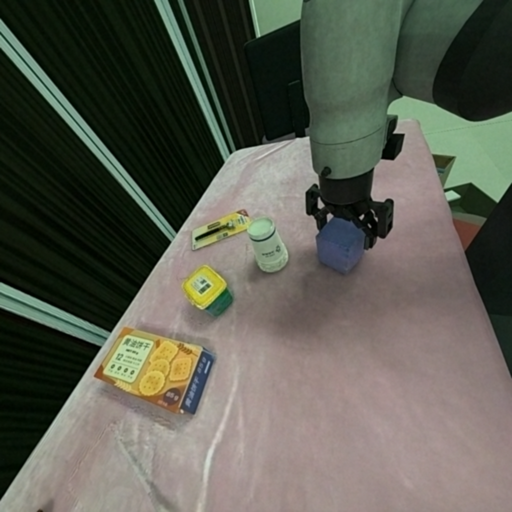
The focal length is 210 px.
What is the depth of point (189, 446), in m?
0.317
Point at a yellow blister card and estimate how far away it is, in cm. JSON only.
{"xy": [203, 236], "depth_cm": 61.5}
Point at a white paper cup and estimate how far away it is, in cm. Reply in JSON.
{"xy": [260, 241], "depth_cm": 41.3}
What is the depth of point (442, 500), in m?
0.223
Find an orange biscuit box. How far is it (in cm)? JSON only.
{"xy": [144, 358], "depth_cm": 37.3}
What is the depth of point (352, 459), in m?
0.260
